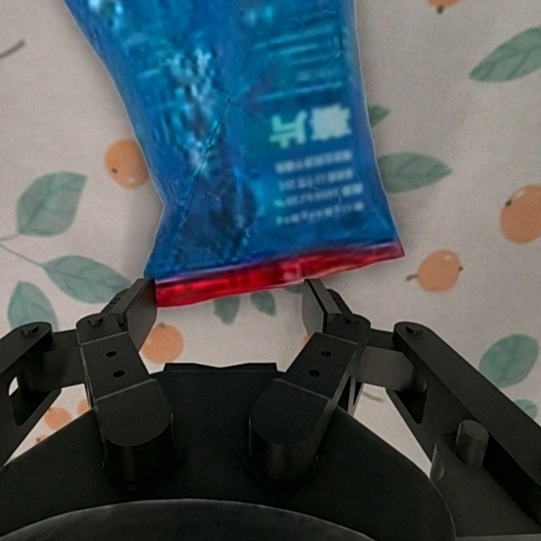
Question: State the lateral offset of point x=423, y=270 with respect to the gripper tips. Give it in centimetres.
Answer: right: 10.2 centimetres

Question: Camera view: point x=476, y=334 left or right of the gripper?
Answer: right

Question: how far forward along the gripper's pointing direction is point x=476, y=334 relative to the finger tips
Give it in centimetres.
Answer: around 1.6 centimetres

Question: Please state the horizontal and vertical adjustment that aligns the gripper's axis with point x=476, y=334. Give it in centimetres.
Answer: right: 13.7 centimetres, down: 3.2 centimetres

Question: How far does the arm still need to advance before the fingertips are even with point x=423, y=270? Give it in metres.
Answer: around 0.015 metres

